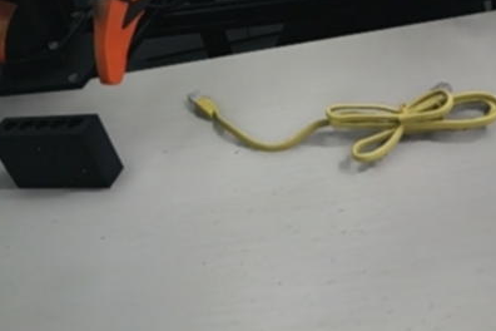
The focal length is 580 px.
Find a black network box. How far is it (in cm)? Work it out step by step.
Location: (49, 152)
Opposite edges: (53, 115), (55, 189)
Size in pixels = √((55 − 53)² + (189 − 115)²) = 74 px
True size ≈ 5.8 cm
Distance = focal length × true size / size in pixels = 580 × 5.8 / 74 = 45.5 cm
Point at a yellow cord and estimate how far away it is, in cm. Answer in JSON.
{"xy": [416, 119], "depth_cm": 39.8}
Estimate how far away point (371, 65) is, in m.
0.50
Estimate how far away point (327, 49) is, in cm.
54.0
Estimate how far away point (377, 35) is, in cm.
54.3
